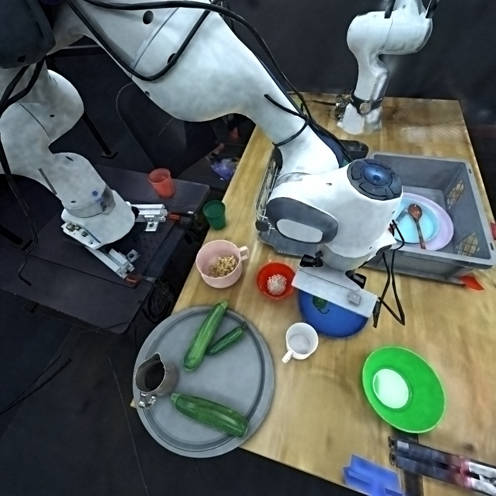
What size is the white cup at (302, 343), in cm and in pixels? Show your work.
Real span ≈ 6.9 cm
Endpoints: (286, 341), (317, 346)
Span in pixels = √((317 − 286)² + (346 − 341)²) = 31 px
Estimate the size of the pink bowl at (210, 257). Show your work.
Real span ≈ 14.0 cm
Endpoints: (213, 287), (227, 240)
Span in pixels = √((227 − 213)² + (287 − 240)²) = 49 px
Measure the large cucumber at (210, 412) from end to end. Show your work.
Real span ≈ 18.6 cm
Endpoints: (171, 397), (247, 428)
Span in pixels = √((247 − 171)² + (428 − 397)²) = 82 px
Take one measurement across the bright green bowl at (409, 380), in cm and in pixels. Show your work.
Real span ≈ 15.6 cm
Endpoints: (378, 414), (429, 364)
Span in pixels = √((429 − 378)² + (414 − 364)²) = 71 px
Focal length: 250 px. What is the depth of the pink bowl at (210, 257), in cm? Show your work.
Depth = focal length × real span ÷ span in pixels = 250 × 14.0 ÷ 49 = 71.4 cm
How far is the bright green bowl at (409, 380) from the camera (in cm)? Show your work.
Depth = focal length × real span ÷ span in pixels = 250 × 15.6 ÷ 71 = 54.9 cm
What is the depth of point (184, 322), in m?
0.69
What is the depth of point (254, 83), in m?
0.29
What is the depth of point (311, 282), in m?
0.42
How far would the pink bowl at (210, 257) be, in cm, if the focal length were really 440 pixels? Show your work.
Depth = focal length × real span ÷ span in pixels = 440 × 14.0 ÷ 49 = 125.7 cm
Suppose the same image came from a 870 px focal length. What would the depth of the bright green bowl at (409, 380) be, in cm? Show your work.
Depth = focal length × real span ÷ span in pixels = 870 × 15.6 ÷ 71 = 191.2 cm
